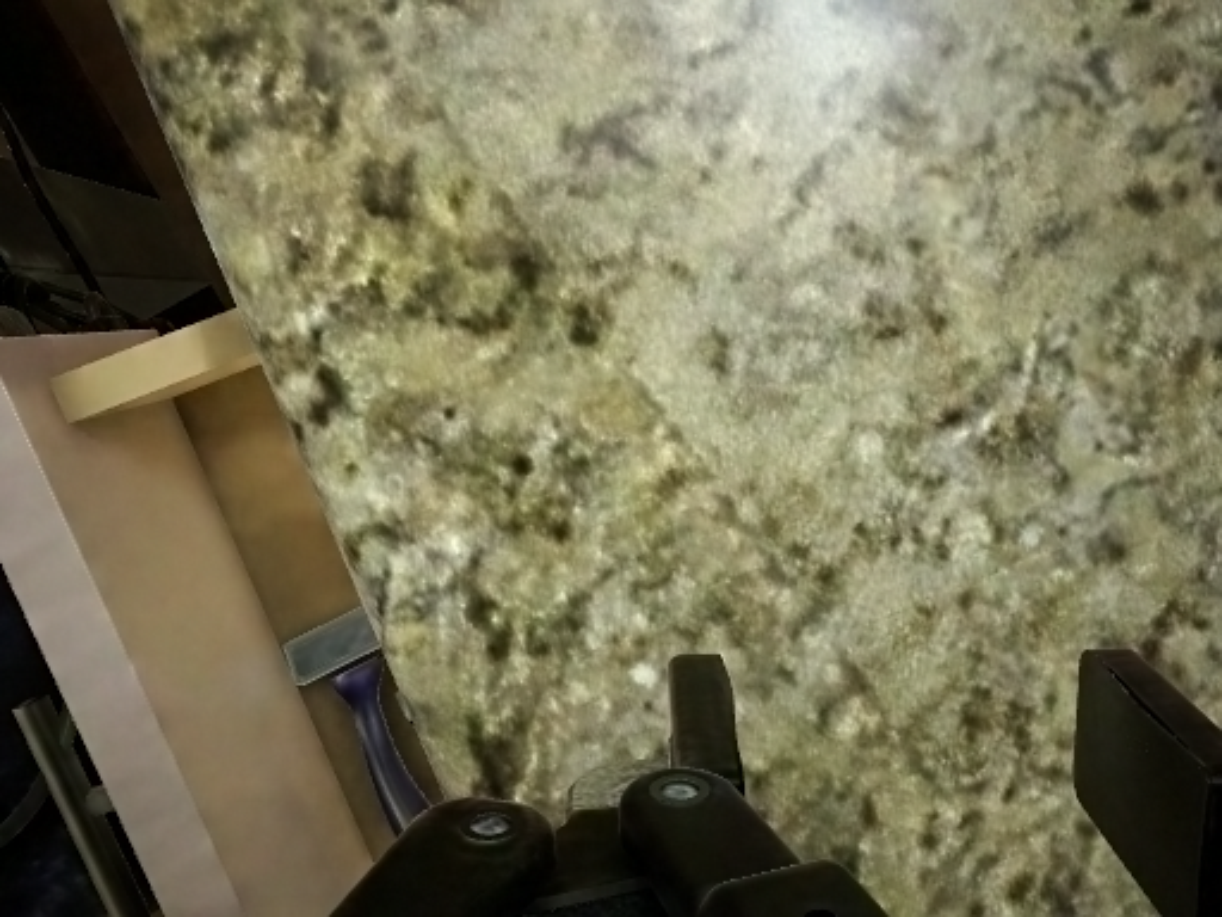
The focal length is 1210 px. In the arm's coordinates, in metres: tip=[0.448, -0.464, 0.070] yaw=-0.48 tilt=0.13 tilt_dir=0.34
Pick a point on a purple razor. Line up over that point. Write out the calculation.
Purple razor: pixel (385, 770)
Going straight down, the gripper lands at: (772, 572)
Offset right in the image ≈ -0.100 m
Offset up in the image ≈ -0.090 m
Image right, in the arm's axes = (cos(yaw), sin(yaw)) = (cos(-0.48), sin(-0.48)) = (0.887, -0.462)
Image up, in the arm's axes = (-sin(yaw), cos(yaw)) = (0.462, 0.887)
Move = offset right * image right + offset up * image up = -0.100 * (0.887, -0.462) + (-0.090) * (0.462, 0.887) = (-0.130, -0.034) m
Target = tip + move = (0.448, -0.464) + (-0.130, -0.034) = (0.318, -0.498) m
Distance to move = sqrt((-0.130)^2 + (-0.034)^2) = 0.134 m
Lined up before moving (within 0.02 m)? 0.134 >= 0.02, so no
